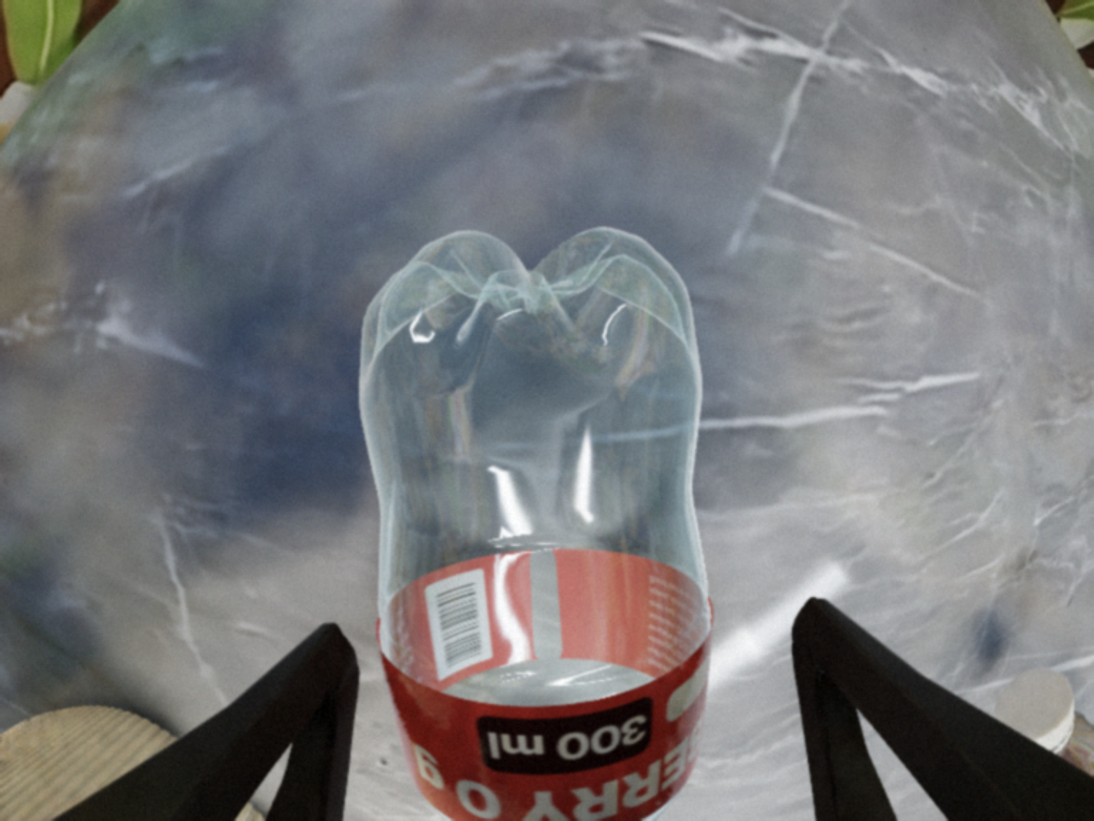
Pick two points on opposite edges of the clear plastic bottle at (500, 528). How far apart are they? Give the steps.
Actual size ~ 4.8 cm
Endpoints: (380, 534), (696, 519)
Apparent size = sqrt((696 - 380)**2 + (534 - 519)**2) = 316 px
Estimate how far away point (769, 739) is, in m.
0.13
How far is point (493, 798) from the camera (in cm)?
6.6
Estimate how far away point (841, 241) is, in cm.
11.9
